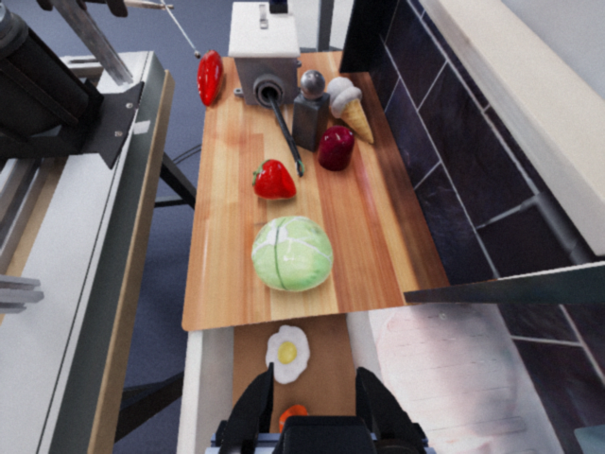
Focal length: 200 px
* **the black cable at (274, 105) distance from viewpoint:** 9.7 inches.
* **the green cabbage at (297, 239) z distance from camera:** 5.3 inches.
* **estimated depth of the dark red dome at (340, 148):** 8.2 inches.
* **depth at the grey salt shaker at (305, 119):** 8.4 inches.
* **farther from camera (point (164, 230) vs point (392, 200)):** Point (164, 230).
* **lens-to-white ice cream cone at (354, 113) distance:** 9.5 inches.
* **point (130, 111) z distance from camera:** 9.7 inches.
